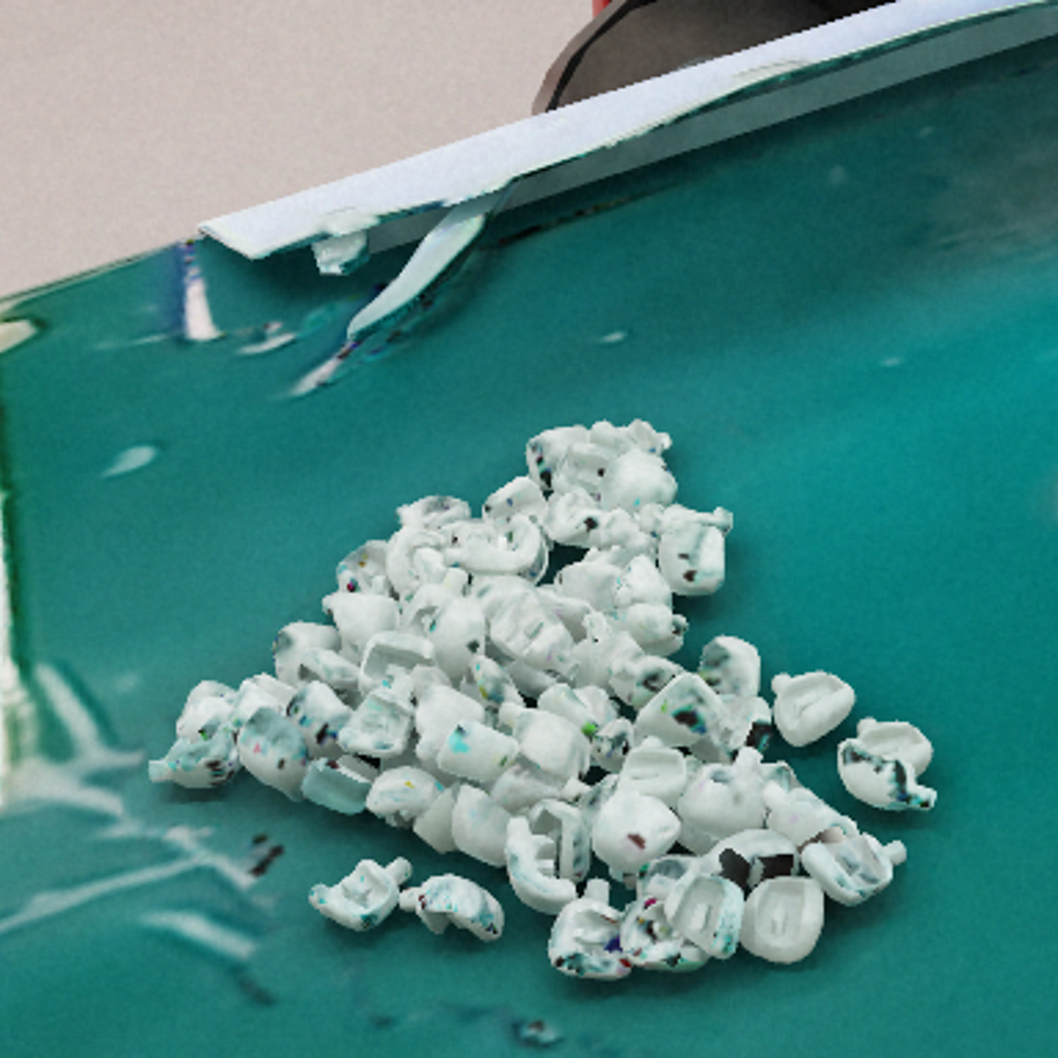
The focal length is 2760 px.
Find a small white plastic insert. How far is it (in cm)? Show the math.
Position in the image: (792, 916)
Endpoints: (775, 961), (789, 876)
Span in pixels = sqrt((789 - 775)^2 + (961 - 876)^2) = 86 px
Physical span: about 1.3 cm
Distance = focal length * physical span / span in pixels = 2760 * 1.3 / 86 = 41.7 cm
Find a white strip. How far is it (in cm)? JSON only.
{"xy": [838, 59], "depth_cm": 53.7}
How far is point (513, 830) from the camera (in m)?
0.405
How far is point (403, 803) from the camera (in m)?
0.415
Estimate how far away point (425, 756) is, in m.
0.416
